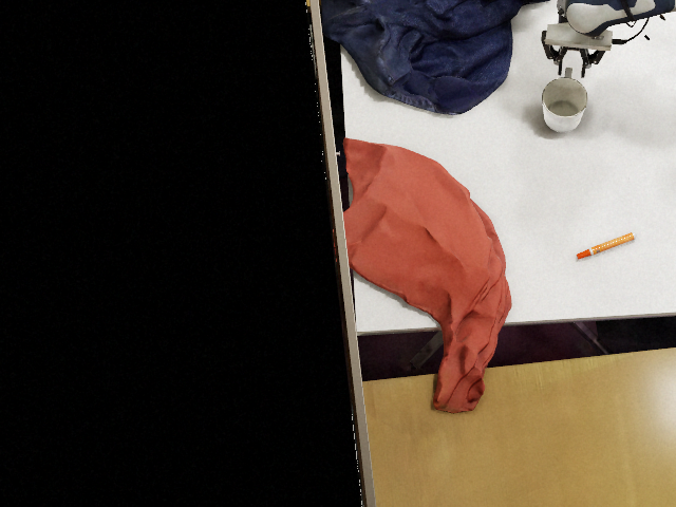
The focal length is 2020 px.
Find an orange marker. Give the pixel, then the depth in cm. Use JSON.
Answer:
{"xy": [593, 249], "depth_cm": 414.0}

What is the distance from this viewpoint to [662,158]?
13.876 ft

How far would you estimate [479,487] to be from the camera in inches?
156.55

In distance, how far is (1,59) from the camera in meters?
5.190

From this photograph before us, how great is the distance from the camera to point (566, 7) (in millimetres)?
3932

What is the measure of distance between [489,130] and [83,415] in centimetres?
125.6

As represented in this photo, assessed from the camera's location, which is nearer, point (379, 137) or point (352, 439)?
point (379, 137)

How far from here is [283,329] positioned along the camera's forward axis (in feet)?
16.025

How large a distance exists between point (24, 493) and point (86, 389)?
289mm

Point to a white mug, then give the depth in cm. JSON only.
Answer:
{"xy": [557, 109], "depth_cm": 427.4}

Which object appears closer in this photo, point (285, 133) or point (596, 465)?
point (596, 465)

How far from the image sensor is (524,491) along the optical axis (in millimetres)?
3970

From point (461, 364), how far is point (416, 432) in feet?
0.529

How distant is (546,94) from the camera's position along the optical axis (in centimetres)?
422.4

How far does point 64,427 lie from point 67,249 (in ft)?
1.499

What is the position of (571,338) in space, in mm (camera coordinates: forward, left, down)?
(4848, -561, 204)

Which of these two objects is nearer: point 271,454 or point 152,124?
point 271,454

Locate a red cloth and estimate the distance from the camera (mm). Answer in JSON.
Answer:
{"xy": [451, 237], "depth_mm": 4101}

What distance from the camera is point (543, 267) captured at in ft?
13.606

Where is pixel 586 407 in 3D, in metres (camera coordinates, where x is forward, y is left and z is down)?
(4.030, -0.496, 0.306)
